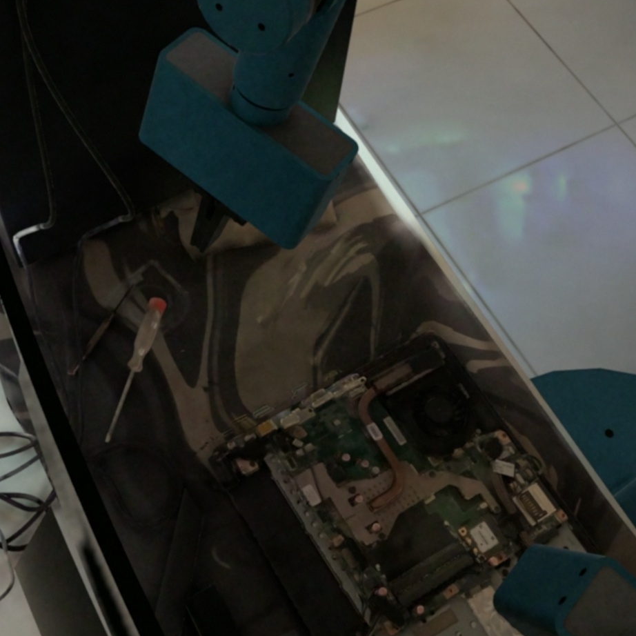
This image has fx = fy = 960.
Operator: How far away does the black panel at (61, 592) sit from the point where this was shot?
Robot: 460 mm
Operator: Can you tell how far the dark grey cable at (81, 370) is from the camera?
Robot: 797 mm
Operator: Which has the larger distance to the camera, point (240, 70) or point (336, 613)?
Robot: point (336, 613)
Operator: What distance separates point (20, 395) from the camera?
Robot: 794 mm
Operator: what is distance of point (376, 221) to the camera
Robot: 909 mm
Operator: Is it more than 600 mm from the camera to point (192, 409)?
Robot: yes
